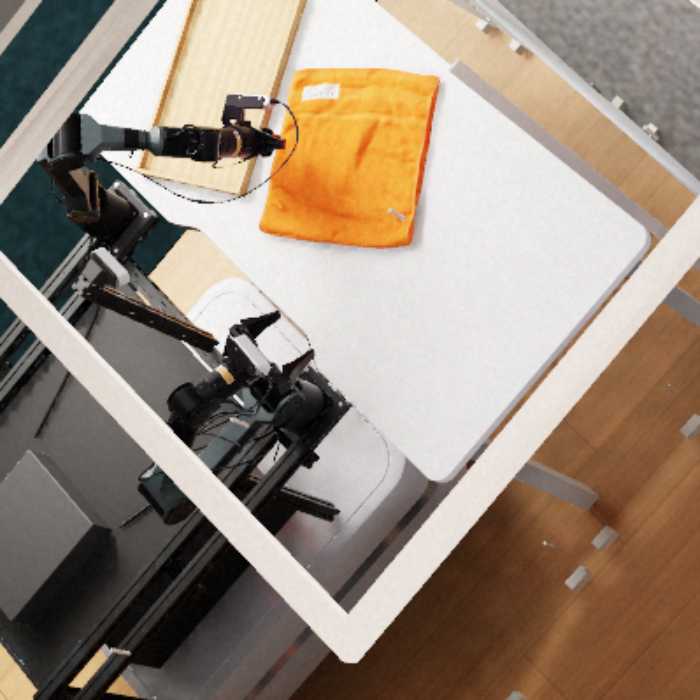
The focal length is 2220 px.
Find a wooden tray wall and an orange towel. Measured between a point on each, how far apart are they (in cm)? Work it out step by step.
Wooden tray wall: at (174, 55), depth ≈ 452.9 cm
Orange towel: at (342, 135), depth ≈ 431.1 cm
Gap in the image plane ≈ 38.8 cm
Depth gap = 452.9 − 431.1 = 21.8 cm
Distance = √(gap in the image plane² + depth gap²) = √(38.8² + 21.8²) = 44.5 cm
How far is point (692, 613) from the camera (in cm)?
455.7
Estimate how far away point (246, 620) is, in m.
4.65
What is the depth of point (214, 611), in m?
4.69
